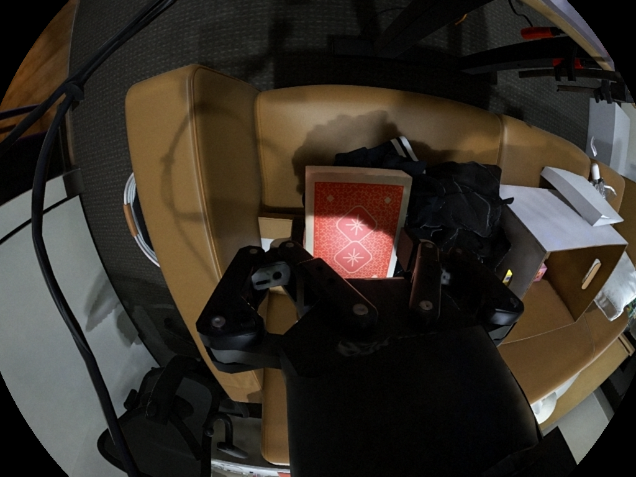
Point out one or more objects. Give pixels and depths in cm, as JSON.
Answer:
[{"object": "white flat box", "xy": [572, 189], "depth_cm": 34.1}]

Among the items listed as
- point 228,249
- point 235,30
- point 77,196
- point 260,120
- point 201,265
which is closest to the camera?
point 201,265

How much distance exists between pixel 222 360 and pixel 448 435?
78 millimetres

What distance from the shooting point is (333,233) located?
0.152 m

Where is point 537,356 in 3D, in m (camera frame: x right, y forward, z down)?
(0.638, 0.416, 0.342)

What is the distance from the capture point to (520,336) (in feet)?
1.437

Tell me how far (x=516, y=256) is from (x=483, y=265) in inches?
15.79

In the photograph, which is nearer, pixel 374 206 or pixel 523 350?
pixel 374 206

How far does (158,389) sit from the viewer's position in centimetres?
70.1

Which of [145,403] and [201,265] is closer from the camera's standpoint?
[201,265]

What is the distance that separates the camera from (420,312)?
76mm

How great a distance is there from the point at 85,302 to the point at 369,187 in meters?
1.687

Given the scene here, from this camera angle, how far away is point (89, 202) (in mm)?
932

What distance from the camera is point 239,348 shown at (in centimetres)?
7.4

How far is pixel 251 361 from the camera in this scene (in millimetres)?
76

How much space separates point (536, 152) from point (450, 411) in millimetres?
759

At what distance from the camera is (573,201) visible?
1.110ft

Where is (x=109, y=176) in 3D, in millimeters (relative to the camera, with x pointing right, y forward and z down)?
(-1090, 874, -327)
